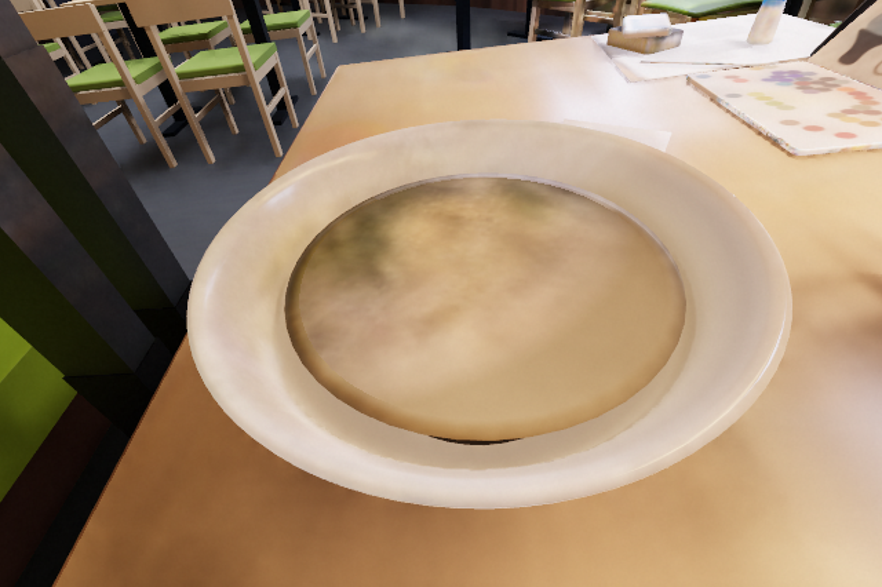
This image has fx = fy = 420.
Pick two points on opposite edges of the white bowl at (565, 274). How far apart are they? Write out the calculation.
Actual size ≈ 17.5 cm
Edge pixels: (187, 313), (792, 313)
Size in pixels = 792 - 187 = 605 px
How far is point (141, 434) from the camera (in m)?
0.217
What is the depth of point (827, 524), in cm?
15.6
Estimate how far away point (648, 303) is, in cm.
14.4
